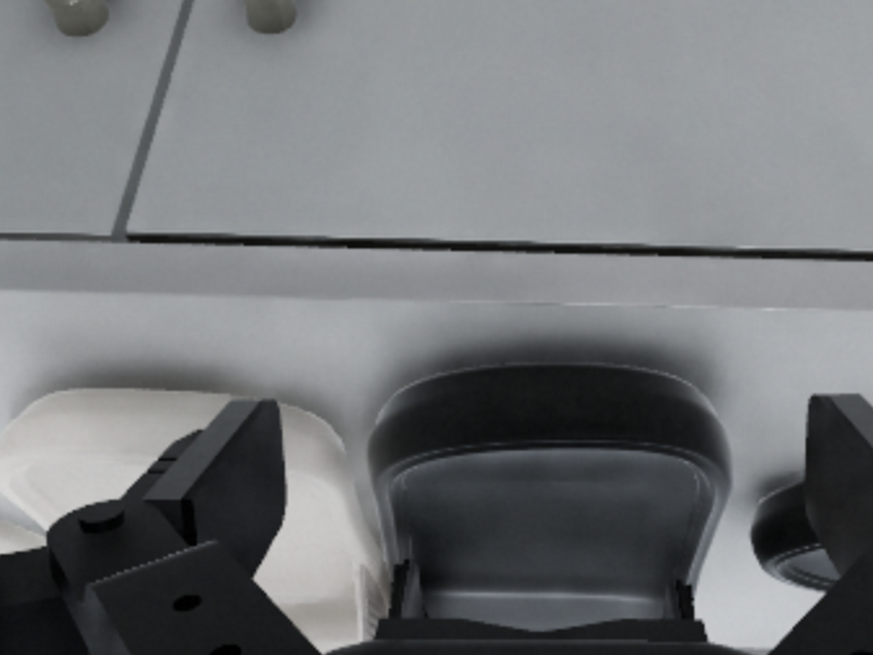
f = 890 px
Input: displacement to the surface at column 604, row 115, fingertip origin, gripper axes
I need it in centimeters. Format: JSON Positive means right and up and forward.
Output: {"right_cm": 1.3, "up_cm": 5.1, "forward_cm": 5.1}
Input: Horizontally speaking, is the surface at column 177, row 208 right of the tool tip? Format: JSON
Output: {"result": false}
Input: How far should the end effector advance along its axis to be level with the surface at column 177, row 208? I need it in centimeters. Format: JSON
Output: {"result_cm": 2.5}
